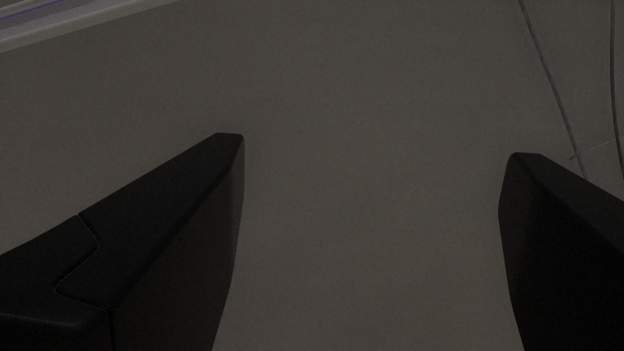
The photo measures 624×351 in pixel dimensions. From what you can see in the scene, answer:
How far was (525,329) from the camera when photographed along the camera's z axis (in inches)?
3.69

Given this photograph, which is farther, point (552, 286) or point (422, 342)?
point (422, 342)

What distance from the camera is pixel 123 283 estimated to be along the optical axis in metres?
0.060

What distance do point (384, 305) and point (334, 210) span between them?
2.8 centimetres

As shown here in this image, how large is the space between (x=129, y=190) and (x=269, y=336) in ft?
0.341

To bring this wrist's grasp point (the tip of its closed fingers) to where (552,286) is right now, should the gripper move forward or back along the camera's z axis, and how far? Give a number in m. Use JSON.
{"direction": "back", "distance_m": 0.022}

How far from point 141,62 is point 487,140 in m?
0.069

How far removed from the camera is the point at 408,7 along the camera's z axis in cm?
13.3

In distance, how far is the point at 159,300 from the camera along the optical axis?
0.224ft

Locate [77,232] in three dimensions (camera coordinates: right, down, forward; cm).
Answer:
(-2.2, 0.5, 6.9)

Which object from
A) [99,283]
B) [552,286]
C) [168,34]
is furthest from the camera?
[168,34]

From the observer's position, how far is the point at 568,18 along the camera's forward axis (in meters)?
0.132

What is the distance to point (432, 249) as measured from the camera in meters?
0.160

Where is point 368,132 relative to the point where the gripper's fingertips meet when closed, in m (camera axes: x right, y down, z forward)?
(0.002, -0.009, 0.039)

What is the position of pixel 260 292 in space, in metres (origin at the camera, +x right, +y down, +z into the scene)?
(-0.012, 0.027, 0.169)

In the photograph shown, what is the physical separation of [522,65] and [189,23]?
62 millimetres

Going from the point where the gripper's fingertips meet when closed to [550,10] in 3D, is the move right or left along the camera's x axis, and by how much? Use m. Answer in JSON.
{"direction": "right", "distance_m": 0.034}

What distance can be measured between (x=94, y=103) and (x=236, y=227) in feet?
0.199

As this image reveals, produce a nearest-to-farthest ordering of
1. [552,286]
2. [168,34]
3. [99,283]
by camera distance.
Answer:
[99,283]
[552,286]
[168,34]

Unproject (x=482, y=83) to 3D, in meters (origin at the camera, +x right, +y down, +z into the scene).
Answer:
(0.032, -0.017, 0.140)

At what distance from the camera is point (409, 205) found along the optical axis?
0.508 ft

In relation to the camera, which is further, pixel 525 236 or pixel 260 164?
pixel 260 164

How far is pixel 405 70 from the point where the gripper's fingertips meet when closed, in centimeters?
3.9

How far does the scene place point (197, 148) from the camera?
9.5 cm

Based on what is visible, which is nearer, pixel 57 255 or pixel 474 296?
pixel 57 255

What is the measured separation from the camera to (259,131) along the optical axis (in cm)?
14.8

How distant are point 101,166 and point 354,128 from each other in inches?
2.11
